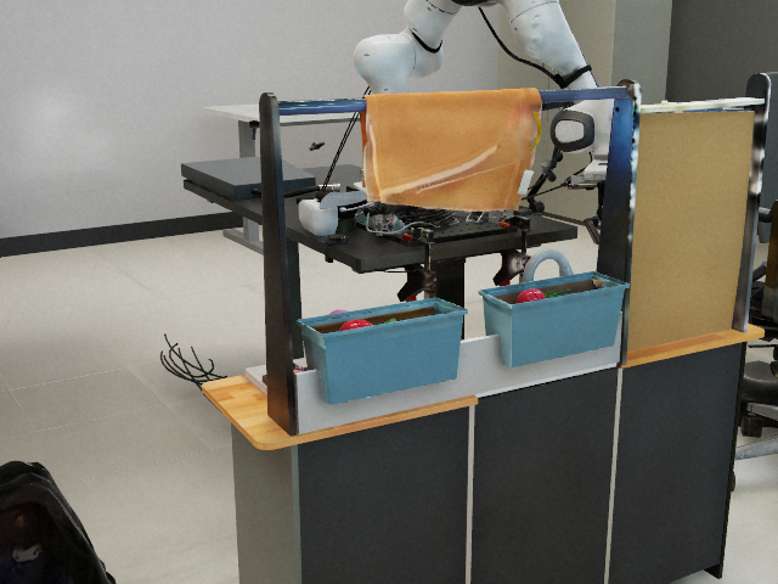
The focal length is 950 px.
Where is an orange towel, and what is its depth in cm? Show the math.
Location: (455, 170)
Endpoints: (450, 91), (454, 210)
Apparent size = sqrt((454 - 450)^2 + (210 - 91)^2) = 119 px
Actual size: about 18.9 cm
Distance from the camera = focal length * actual size / apparent size = 950 * 18.9 / 119 = 150.9 cm
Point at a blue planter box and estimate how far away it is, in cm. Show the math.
Location: (437, 352)
Endpoints: (306, 363), (460, 338)
Apparent size = sqrt((460 - 306)^2 + (363 - 338)^2) = 156 px
Actual size: about 25.4 cm
Distance from the camera = focal length * actual size / apparent size = 950 * 25.4 / 156 = 154.7 cm
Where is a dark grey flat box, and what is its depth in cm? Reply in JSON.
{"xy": [209, 173], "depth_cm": 287.2}
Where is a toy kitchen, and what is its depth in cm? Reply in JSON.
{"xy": [535, 482], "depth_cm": 176.3}
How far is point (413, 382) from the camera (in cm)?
152.8
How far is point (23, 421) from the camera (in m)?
2.956
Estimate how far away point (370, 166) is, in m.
1.451
